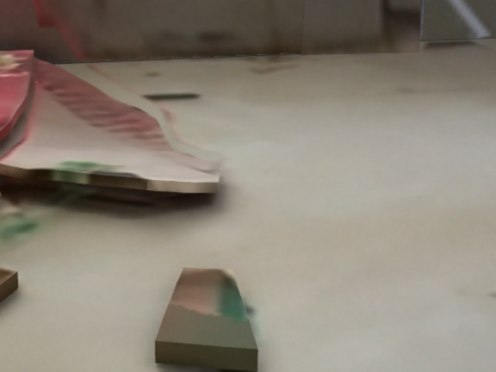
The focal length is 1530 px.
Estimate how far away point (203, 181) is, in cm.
40.2
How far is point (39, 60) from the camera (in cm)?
49.8
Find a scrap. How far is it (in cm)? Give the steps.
Position in the image: (220, 327)
Endpoints: (164, 314), (248, 320)
Span in the image = √((248 − 164)² + (320 − 314)²) = 84 px
Actual span ≈ 1.9 cm
Distance = focal length × actual span ÷ span in the image = 1530 × 1.9 ÷ 84 = 34.6 cm
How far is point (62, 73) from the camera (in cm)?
48.7
